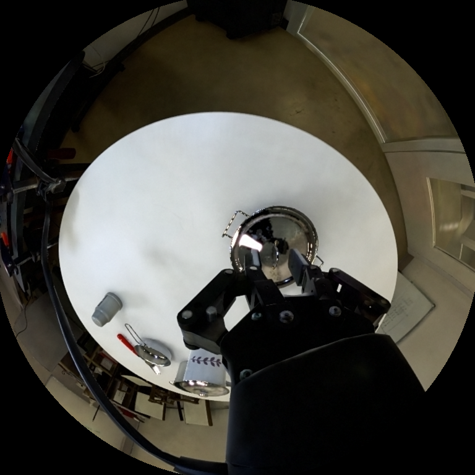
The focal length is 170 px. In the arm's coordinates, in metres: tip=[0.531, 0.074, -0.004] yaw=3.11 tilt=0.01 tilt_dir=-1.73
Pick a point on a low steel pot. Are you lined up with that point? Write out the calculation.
Low steel pot: at (292, 209)
Going straight down, the gripper lands at: (271, 251)
Gap right in the image: about 0.021 m
Gap up in the image: about 0.047 m
Image right, in the arm's axes = (cos(yaw), sin(yaw)) = (cos(3.11), sin(3.11)) = (-1.000, 0.032)
Image up, in the arm's axes = (-sin(yaw), cos(yaw)) = (-0.032, -1.000)
Move = gap right * image right + gap up * image up = 0.021 * (-1.000, 0.032) + 0.047 * (-0.032, -1.000) = (-0.023, -0.046) m
Target = tip + move = (0.531, 0.074) + (-0.023, -0.046) = (0.508, 0.028) m
Length of the move = sqrt((-0.023)^2 + (-0.046)^2) = 0.051 m
Lined up (within 0.02 m)? 0.051 >= 0.02, so no
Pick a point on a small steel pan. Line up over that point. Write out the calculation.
Small steel pan: at (154, 357)
Going straight down, the gripper lands at: (271, 251)
Gap right in the image: about -0.255 m
Gap up in the image: about -0.344 m
Image right, in the arm's axes = (cos(yaw), sin(yaw)) = (cos(3.11), sin(3.11)) = (-1.000, 0.032)
Image up, in the arm's axes = (-sin(yaw), cos(yaw)) = (-0.032, -1.000)
Move = gap right * image right + gap up * image up = -0.255 * (-1.000, 0.032) + (-0.344) * (-0.032, -1.000) = (0.266, 0.336) m
Target = tip + move = (0.531, 0.074) + (0.266, 0.336) = (0.797, 0.410) m
Length of the move = sqrt(0.266^2 + 0.336^2) = 0.429 m
Lined up already (within 0.02 m)? 0.429 >= 0.02, so no
